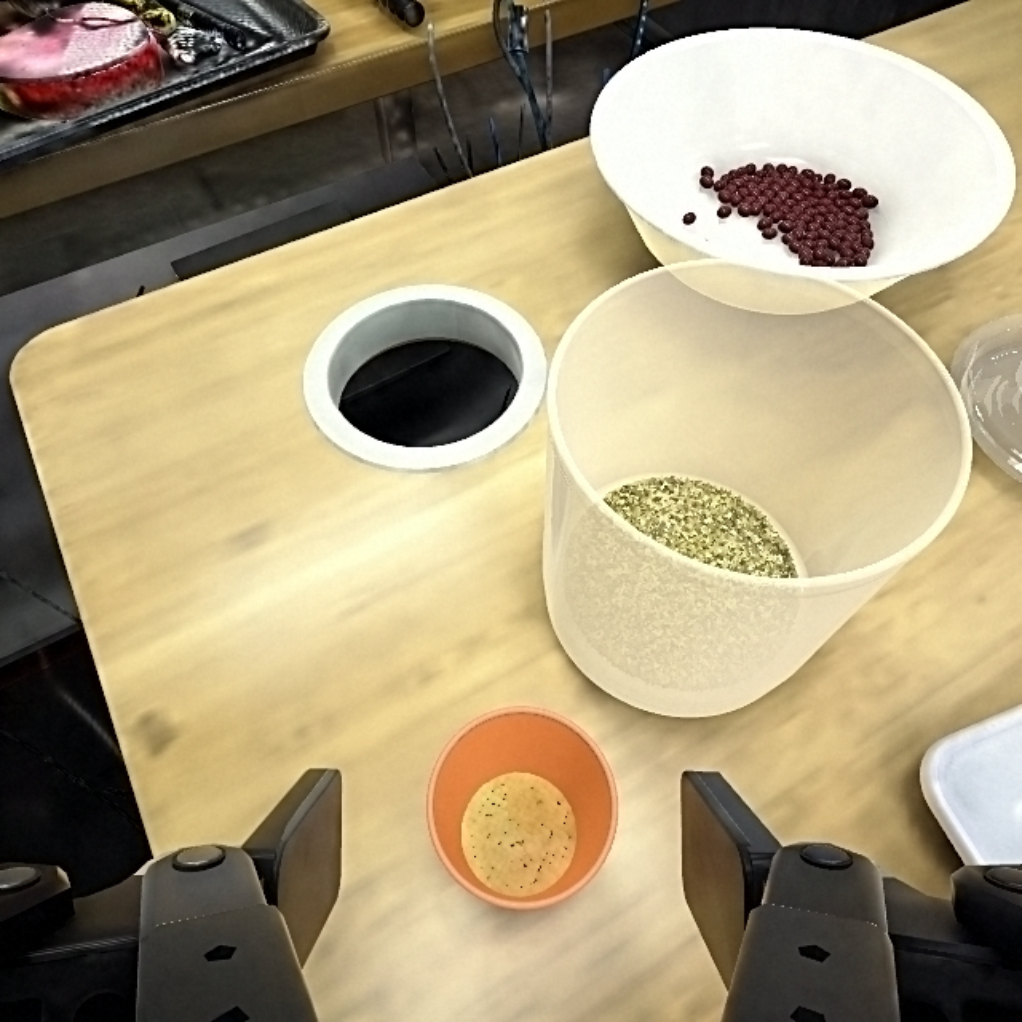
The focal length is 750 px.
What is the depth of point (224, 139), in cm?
55.2
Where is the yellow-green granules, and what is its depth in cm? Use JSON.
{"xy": [713, 542], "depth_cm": 23.6}
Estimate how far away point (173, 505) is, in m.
0.261
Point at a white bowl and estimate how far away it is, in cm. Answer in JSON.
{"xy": [663, 130], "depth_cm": 33.2}
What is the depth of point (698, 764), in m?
0.215
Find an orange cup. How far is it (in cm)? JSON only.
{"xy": [507, 736], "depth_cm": 18.2}
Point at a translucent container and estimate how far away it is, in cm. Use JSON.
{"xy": [871, 491], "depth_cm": 19.5}
